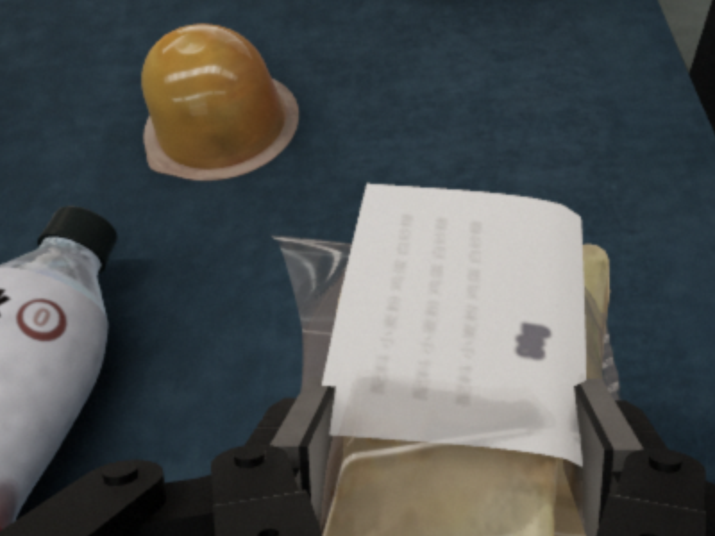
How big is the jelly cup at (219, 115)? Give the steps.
Actual size ≈ 8.2 cm
Opposite edges: (217, 25), (222, 180)
Size in pixels = sqrt((222 - 217)^2 + (180 - 25)^2) = 155 px
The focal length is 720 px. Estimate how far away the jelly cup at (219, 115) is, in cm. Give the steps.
Depth = focal length * actual size / size in pixels = 720 * 8.2 / 155 = 38.1 cm
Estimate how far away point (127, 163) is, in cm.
41.4
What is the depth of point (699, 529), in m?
0.09
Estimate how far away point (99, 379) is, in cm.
33.9
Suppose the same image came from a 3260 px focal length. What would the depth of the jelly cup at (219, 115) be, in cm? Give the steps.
Depth = focal length * actual size / size in pixels = 3260 * 8.2 / 155 = 172.5 cm
